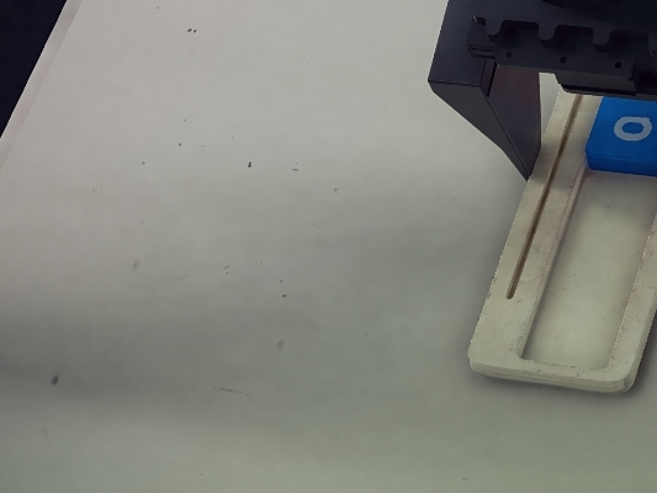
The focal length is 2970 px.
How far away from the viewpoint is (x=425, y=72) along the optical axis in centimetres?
119.6

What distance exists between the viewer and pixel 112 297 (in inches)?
45.18

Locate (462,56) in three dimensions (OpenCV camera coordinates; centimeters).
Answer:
(4.9, -6.9, 108.3)

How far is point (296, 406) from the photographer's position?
3.590ft

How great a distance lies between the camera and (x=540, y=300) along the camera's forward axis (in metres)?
1.10

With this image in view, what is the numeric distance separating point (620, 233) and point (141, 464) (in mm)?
199

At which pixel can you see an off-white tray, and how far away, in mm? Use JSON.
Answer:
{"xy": [560, 308], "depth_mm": 1096}

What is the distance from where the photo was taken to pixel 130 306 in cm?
114.3

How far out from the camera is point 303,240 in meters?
1.15

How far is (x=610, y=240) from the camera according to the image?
43.81 inches

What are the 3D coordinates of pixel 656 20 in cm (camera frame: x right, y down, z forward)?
(11.5, -7.9, 104.1)

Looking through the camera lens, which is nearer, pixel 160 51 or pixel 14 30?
pixel 160 51

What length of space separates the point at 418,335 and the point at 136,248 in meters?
0.13

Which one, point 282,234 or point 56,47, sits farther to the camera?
point 56,47

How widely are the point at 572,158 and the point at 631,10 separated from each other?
0.344 ft

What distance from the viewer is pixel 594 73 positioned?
1045 mm

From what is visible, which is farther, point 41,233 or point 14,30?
point 14,30

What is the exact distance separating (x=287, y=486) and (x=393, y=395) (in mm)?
53
